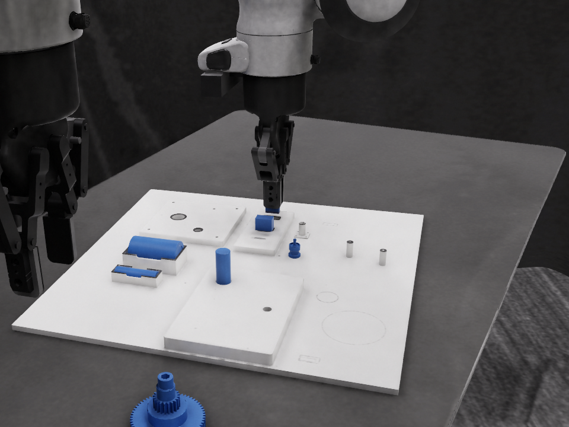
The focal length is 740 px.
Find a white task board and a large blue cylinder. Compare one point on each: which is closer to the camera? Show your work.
White task board: at (299, 317), depth ≈ 75.2 cm
Large blue cylinder: at (152, 245), depth ≈ 84.8 cm
Comparison: 75.2 < 84.8
Closer: white task board
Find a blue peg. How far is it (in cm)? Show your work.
Position in the image: (223, 273)
Opposite edges: (222, 247), (223, 285)
Size in pixels = √((223 − 222)² + (285 − 247)²) = 38 px
Real size ≈ 4.0 cm
Depth = focal length × real size / size in pixels = 740 × 4.0 / 38 = 77.9 cm
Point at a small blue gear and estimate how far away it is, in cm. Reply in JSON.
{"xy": [165, 404], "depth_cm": 59.6}
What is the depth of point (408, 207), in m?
1.01
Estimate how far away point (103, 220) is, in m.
1.01
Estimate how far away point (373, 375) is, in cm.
66.0
